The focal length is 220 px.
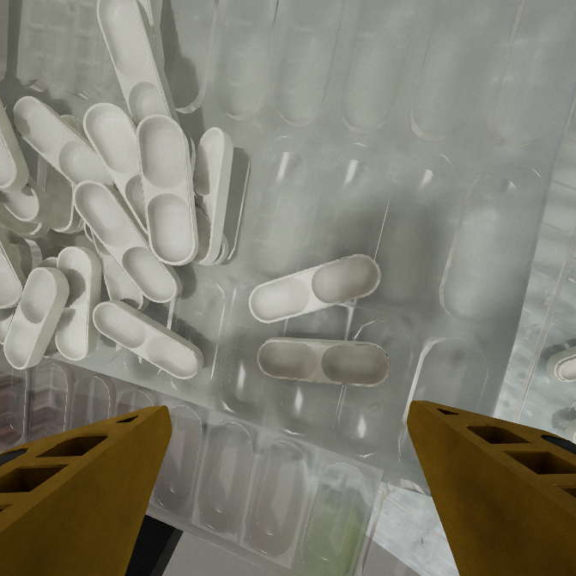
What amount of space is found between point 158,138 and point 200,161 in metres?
0.02

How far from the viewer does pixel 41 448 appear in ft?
0.18

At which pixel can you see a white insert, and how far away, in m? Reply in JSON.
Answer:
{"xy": [350, 372], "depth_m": 0.105}

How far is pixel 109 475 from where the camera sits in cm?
5.5

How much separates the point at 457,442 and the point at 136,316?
0.472ft

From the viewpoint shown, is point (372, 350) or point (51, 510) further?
point (372, 350)

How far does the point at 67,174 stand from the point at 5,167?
29 mm

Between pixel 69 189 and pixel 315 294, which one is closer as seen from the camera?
pixel 315 294

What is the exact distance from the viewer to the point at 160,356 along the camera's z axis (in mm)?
125

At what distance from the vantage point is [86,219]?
0.11 meters

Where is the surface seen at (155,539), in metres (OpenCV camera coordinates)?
(-0.130, 0.250, 0.207)

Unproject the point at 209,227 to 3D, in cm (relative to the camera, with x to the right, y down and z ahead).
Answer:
(-3.9, -2.9, 11.7)

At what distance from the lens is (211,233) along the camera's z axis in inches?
4.32

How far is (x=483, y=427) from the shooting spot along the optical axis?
6.2 cm

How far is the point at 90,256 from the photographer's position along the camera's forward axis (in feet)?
0.40

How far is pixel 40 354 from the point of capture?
12.6cm

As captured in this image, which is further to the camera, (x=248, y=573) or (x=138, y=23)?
(x=248, y=573)

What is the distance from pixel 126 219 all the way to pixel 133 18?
8.2 centimetres
